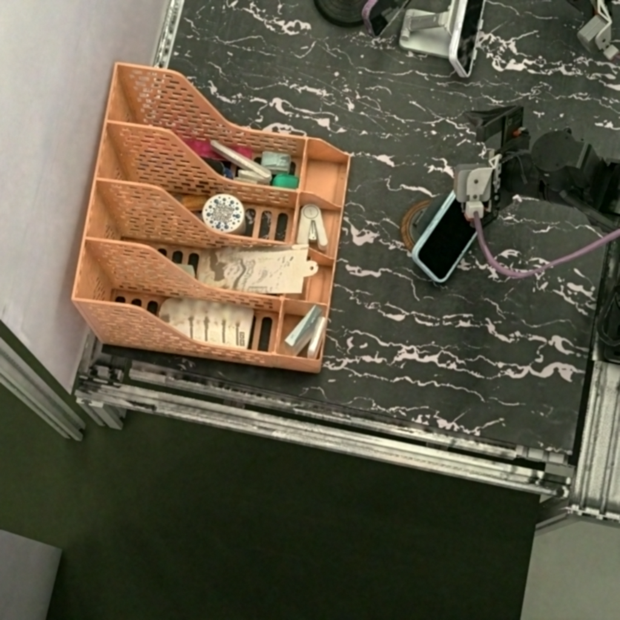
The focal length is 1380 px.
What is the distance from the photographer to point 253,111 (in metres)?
2.095

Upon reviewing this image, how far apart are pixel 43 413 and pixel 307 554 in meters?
0.506

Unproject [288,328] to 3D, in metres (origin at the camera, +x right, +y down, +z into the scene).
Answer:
(-0.031, 0.027, 2.017)

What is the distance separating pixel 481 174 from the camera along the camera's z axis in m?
1.680

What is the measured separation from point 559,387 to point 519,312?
12.4cm

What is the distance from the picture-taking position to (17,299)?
156.0 cm

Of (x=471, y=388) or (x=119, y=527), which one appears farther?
(x=119, y=527)

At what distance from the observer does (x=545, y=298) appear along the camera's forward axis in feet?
6.677

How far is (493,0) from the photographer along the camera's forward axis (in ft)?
7.021

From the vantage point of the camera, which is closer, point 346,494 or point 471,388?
point 471,388

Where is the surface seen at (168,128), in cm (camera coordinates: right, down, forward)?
(-21.4, -27.5, 208.7)

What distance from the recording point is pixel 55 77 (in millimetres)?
1530

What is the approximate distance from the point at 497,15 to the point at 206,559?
38.66 inches

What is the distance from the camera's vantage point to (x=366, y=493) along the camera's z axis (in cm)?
226.7

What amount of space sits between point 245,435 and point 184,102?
620mm

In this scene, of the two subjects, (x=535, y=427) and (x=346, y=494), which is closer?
(x=535, y=427)

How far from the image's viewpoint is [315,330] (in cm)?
191.4

